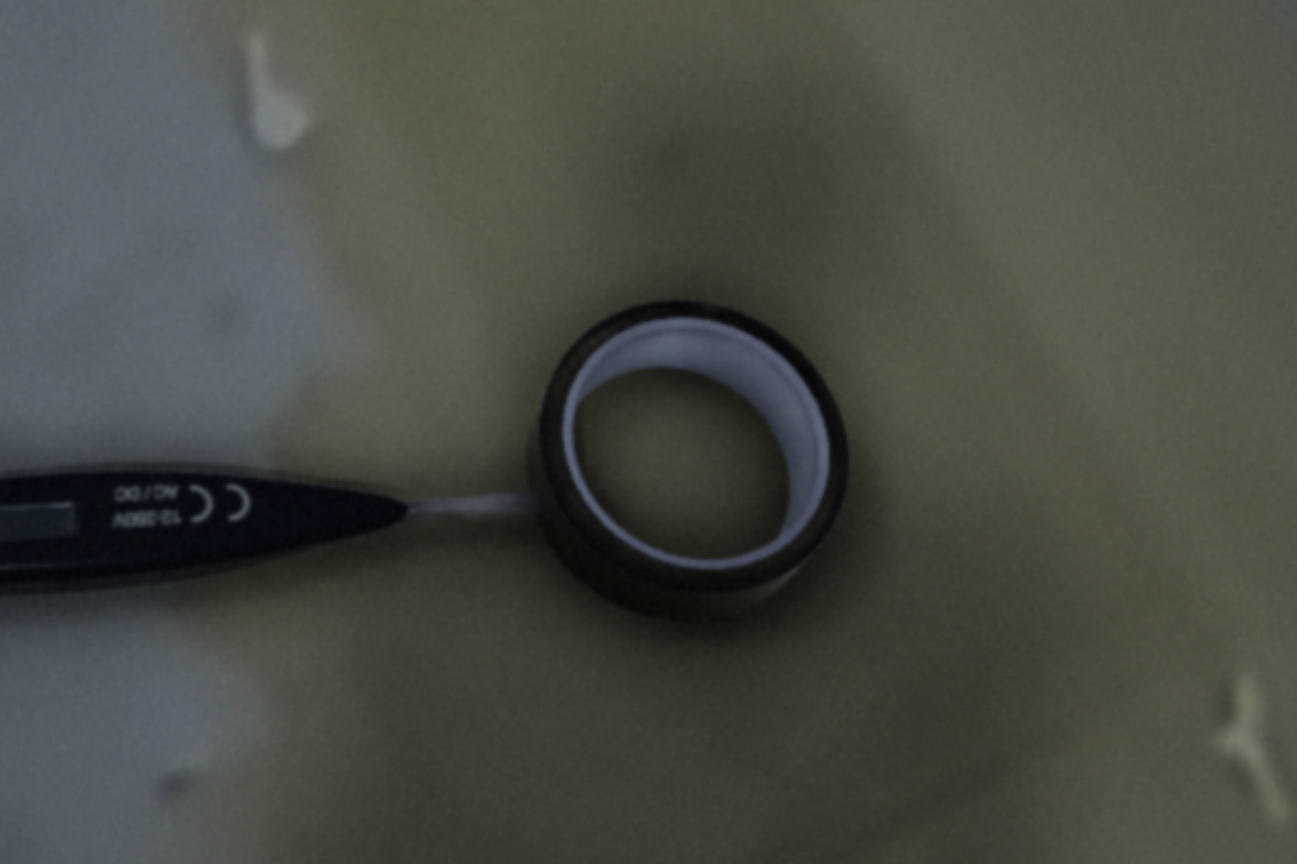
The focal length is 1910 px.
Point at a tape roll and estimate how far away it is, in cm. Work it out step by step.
Location: (600, 560)
Edges: (569, 572), (795, 346)
Size in pixels = √((795 - 569)² + (572 - 346)²) = 320 px
True size ≈ 5.3 cm
Depth = focal length · true size / size in pixels = 1910 · 5.3 / 320 = 31.6 cm
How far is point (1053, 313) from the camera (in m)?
0.349
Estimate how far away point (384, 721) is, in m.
0.297
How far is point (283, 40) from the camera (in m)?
0.348
